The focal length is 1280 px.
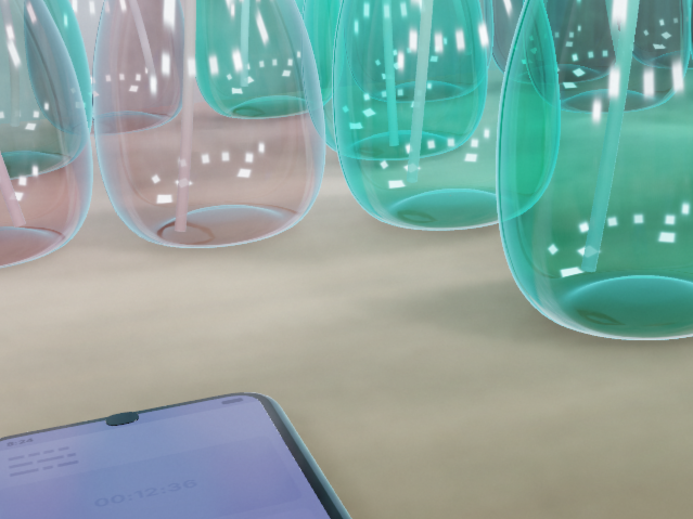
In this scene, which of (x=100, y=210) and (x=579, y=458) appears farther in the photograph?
(x=100, y=210)

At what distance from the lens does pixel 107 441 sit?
0.990 ft

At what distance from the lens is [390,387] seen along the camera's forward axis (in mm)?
346

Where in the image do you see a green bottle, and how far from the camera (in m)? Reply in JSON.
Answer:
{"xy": [628, 74], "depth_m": 0.329}

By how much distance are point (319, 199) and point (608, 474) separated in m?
0.264

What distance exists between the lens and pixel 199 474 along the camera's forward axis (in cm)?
28.2

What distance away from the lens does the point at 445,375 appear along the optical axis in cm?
35.0

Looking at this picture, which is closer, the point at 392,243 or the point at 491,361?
the point at 491,361

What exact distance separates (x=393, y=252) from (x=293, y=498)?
0.199 meters

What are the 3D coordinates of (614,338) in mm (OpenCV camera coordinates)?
(77, 23, 366)

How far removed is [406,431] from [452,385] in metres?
0.030

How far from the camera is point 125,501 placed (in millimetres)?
273

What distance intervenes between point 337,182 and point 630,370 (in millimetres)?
238

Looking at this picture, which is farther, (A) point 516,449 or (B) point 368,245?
(B) point 368,245

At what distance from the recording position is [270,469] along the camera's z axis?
0.281 m

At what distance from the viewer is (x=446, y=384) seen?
345mm

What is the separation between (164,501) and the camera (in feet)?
0.891

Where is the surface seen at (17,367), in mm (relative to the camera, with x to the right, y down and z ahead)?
(-96, 32, 381)
